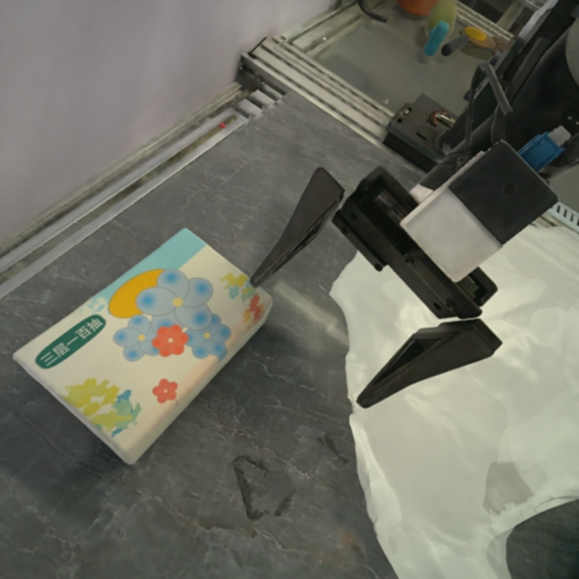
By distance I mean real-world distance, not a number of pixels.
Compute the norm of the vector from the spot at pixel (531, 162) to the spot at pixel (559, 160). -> 0.021 metres.
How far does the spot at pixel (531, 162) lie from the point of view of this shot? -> 0.143 metres.
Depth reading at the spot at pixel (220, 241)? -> 0.355 metres.
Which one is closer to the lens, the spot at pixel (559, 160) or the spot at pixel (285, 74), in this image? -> The spot at pixel (559, 160).
